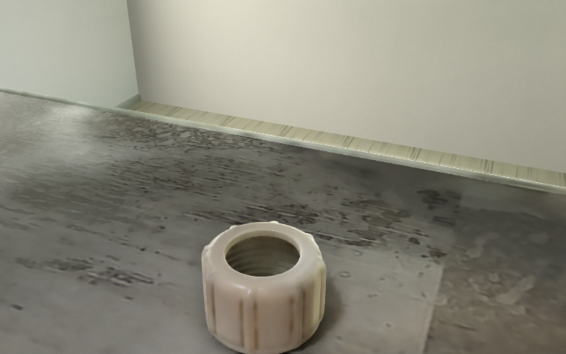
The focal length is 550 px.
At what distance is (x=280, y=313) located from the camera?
0.159m

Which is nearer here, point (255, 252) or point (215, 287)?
point (215, 287)

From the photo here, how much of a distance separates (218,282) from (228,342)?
0.021m

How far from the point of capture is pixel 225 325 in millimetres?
165

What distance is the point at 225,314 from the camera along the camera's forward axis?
0.163 metres

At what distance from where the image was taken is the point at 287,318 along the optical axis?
0.161m

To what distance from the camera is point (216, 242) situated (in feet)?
0.573

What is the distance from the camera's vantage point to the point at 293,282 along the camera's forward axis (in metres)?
0.159

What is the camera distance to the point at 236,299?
0.157 metres

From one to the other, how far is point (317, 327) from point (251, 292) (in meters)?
0.032

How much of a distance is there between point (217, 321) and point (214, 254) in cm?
2.0

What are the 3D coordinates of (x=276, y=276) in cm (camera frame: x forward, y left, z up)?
(16.0, 0.2, -2.9)

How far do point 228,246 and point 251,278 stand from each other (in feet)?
0.062

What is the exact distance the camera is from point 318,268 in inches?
6.54

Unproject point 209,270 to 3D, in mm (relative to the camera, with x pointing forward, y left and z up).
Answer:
(164, 22, -28)
